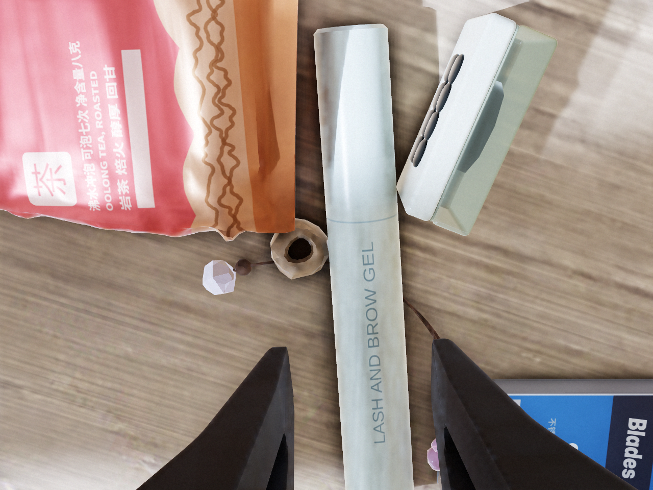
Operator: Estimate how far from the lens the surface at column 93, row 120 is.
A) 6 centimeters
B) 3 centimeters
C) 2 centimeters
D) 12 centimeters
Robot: D)
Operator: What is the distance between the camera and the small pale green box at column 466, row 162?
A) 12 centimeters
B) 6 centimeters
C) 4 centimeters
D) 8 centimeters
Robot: A)
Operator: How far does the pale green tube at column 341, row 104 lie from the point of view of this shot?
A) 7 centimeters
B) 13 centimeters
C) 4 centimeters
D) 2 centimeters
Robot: B)
